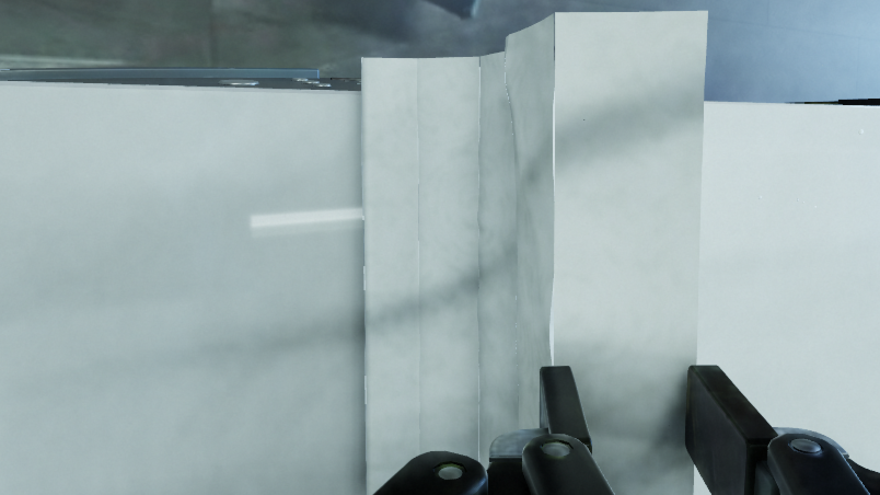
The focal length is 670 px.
(1) wrist view, fingers at the point at <114, 271>, up or down?
Solution: up
(2) Sideways distance, fingertips to the point at <185, 334>? Use centimeters. Leave out the unit. Positive means right.
Solution: -13.8
(3) Does the extended centerline of the gripper come within 3 centimetres of the point at <509, 414>?
Solution: no
(4) Is the point at <114, 271> leftward or rightward of the gripper?
Solution: left
(5) Looking down the gripper's axis, how far ahead of the tips is the point at <114, 271>? Use centimeters. Leave out the unit.
Solution: 6.4
